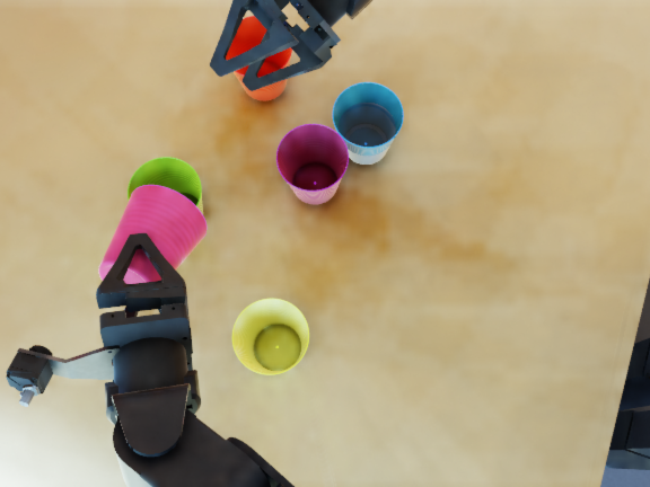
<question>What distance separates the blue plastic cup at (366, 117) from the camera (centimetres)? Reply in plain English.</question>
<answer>The blue plastic cup at (366, 117) is at a depth of 87.6cm.</answer>
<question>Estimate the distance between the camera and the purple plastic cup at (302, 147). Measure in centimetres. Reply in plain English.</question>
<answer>Seen from the camera, the purple plastic cup at (302, 147) lies at a depth of 87.5cm.</answer>
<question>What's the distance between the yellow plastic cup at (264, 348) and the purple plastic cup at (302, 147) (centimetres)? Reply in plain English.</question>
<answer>Taking depth into account, the yellow plastic cup at (264, 348) and the purple plastic cup at (302, 147) are 22.6cm apart.</answer>
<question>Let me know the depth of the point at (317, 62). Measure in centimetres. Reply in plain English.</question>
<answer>In camera coordinates, the point at (317, 62) has a depth of 78.4cm.</answer>
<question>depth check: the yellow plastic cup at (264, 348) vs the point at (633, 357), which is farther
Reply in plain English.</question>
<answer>Ranking the yellow plastic cup at (264, 348) and the point at (633, 357) by depth, the farther comes out as the point at (633, 357).</answer>
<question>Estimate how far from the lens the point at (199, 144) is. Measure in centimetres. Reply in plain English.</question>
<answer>The distance from the camera to the point at (199, 144) is 92.1cm.</answer>
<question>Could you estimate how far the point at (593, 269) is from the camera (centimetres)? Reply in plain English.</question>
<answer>The point at (593, 269) appears at a camera distance of 87.2cm.</answer>
